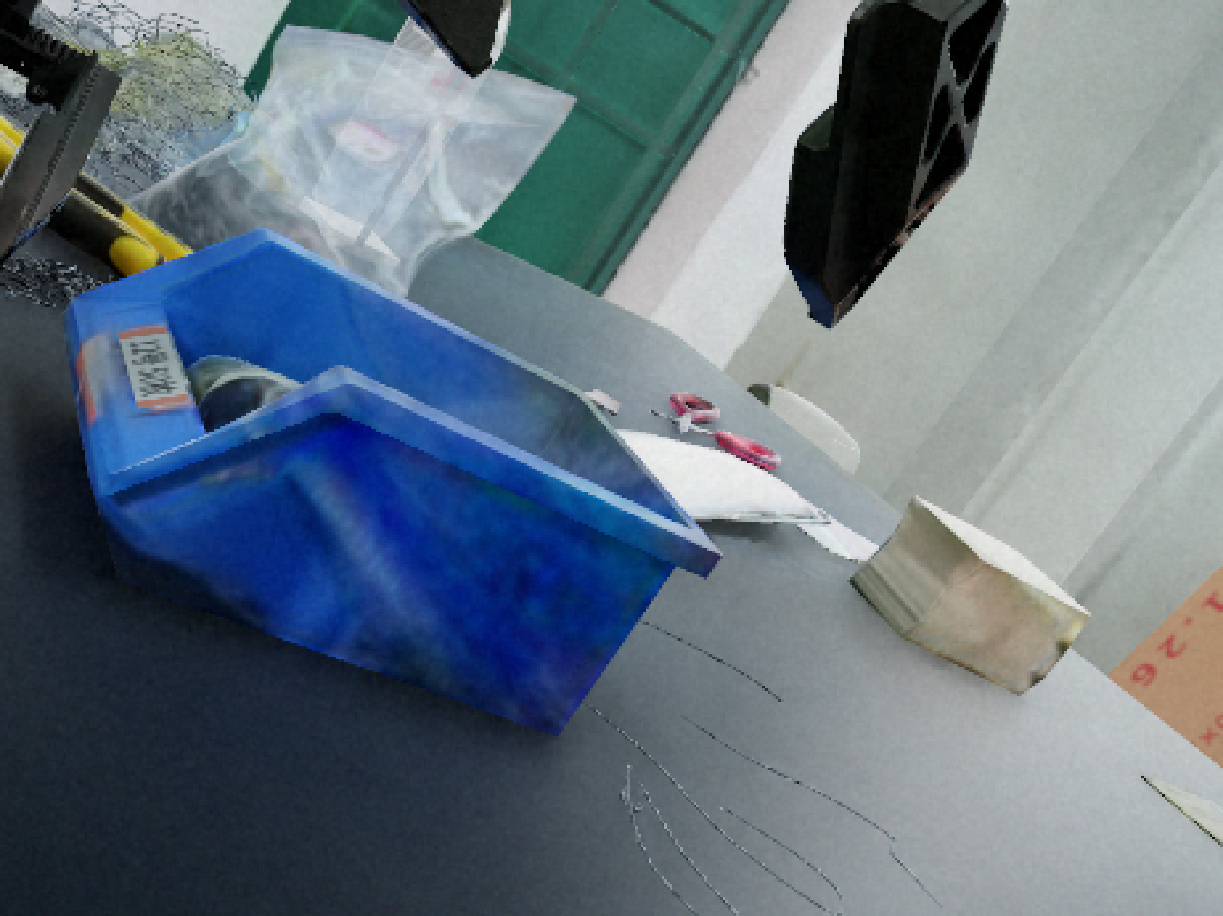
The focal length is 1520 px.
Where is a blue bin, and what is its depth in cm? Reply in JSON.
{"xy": [297, 509], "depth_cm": 42.1}
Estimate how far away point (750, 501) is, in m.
0.917
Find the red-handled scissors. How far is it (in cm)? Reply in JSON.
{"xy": [724, 438], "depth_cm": 115.3}
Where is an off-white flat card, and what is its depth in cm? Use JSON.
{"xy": [1192, 808], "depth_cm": 96.8}
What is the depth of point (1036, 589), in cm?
92.2
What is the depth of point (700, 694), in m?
0.613
